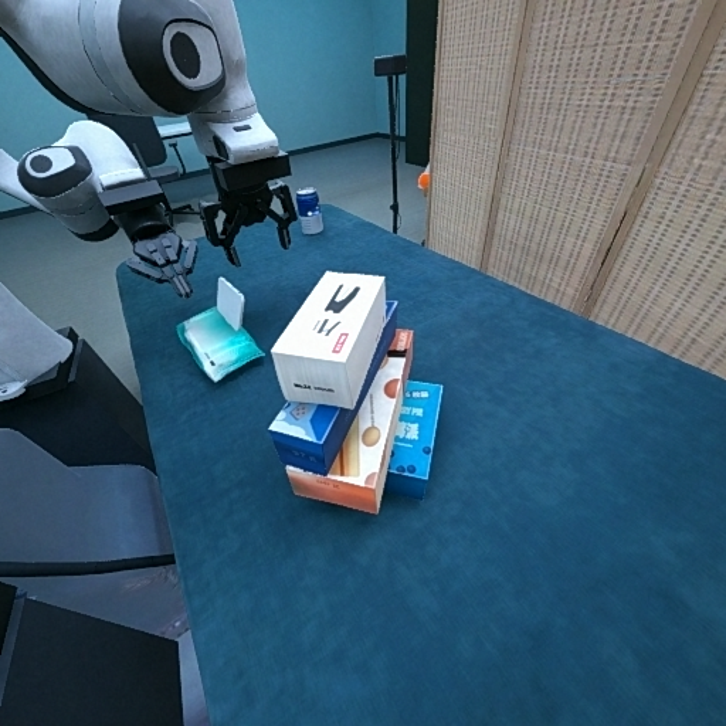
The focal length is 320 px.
- Estimate the depth separation of point (644,297) relative to the white box at (343,342). I need it in millimeters. Number only.
= 606
- Checking: how far is the long blue cracker box at (304,436) from my camera right now? I need it in millimeters. Number only.
= 259
- What is the depth value of the teal wet wipes pack at (229,339)? I need it in millimeters. Number only.
= 553
- The blue cookie box at (423,421) — depth? I need it in millimeters. Number only.
= 385
- Tell me if point (375,474) is beyond 200 mm from the camera. Reply YES or NO.
= YES
